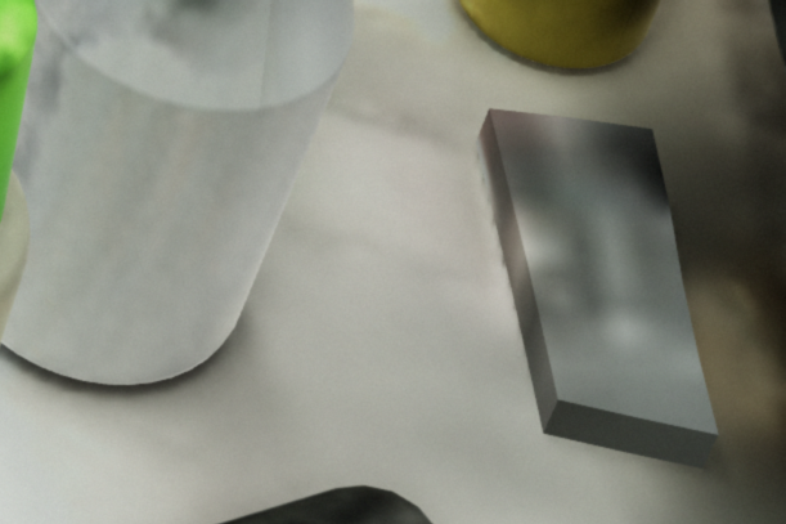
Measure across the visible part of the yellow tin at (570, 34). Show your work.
Actual span ≈ 2.3 cm
Edge pixels: (483, 33), (646, 35)
Span in pixels = √((646 − 483)² + (35 − 33)²) = 163 px
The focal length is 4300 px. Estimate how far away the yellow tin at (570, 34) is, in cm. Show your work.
Distance from the camera = focal length × actual span / span in pixels = 4300 × 2.3 / 163 = 60.7 cm
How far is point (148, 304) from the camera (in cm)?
52.1
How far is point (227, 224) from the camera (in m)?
0.512
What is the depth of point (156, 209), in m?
0.507
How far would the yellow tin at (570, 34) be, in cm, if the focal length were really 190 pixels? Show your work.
Distance from the camera = focal length × actual span / span in pixels = 190 × 2.3 / 163 = 2.7 cm
